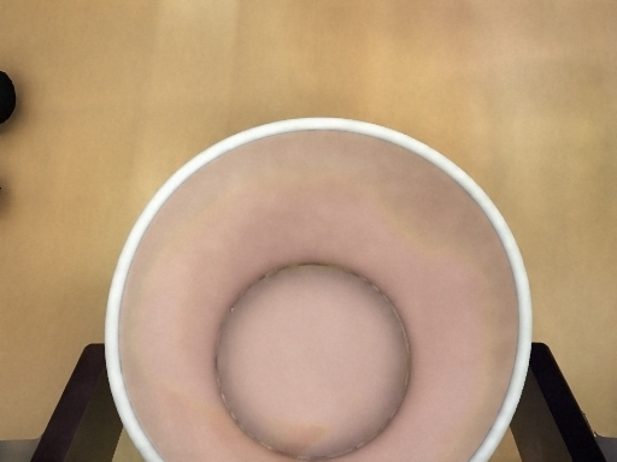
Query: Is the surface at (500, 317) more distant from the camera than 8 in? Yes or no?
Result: no
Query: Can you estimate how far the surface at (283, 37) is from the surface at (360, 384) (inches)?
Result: The segment joining the surface at (360, 384) and the surface at (283, 37) has a length of 4.6 in.
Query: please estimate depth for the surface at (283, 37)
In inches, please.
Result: The surface at (283, 37) has a depth from the camera of 9.8 in.
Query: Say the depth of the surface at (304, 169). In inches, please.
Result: Looking through the camera, the surface at (304, 169) is about 6.4 in away.
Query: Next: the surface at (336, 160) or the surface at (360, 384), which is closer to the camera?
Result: Between the surface at (360, 384) and the surface at (336, 160), the nearer to the camera turns out to be the surface at (336, 160).
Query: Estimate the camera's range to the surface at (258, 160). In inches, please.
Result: The surface at (258, 160) has a depth from the camera of 6.0 in.
